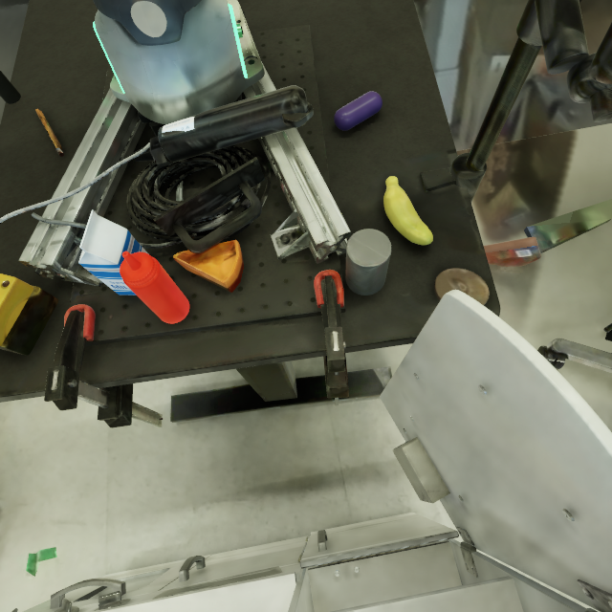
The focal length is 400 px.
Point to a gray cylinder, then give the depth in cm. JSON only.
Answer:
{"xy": [368, 273], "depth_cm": 39.0}

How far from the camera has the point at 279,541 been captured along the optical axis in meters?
0.949

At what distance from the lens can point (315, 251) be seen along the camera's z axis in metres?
0.429

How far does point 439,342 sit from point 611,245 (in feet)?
3.973

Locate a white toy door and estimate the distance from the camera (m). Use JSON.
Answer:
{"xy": [557, 501], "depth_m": 0.290}

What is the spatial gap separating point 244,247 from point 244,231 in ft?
0.067

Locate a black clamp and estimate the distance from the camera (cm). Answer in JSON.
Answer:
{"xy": [112, 406], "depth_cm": 45.2}

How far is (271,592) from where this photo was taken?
55.9 cm

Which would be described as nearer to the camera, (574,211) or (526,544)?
(526,544)

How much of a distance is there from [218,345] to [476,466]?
295mm

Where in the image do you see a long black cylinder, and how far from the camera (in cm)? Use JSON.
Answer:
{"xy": [290, 103], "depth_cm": 42.0}

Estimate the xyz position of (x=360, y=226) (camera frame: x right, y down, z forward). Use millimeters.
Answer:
(65, -94, 471)

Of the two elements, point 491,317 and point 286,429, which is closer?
point 491,317

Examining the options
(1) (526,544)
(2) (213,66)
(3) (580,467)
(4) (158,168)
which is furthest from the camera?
(4) (158,168)

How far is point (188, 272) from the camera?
44.9cm

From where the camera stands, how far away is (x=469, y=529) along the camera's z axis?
0.547m

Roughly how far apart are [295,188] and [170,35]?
0.601 ft

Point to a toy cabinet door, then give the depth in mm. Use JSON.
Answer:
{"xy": [394, 532], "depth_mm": 726}

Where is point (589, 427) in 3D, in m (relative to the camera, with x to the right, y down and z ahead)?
(0.155, 0.067, 0.220)

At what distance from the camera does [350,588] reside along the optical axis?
2.050ft

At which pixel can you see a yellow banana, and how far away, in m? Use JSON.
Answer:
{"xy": [408, 216], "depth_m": 0.437}

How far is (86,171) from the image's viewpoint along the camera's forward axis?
475mm

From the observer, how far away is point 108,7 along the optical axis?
364 millimetres
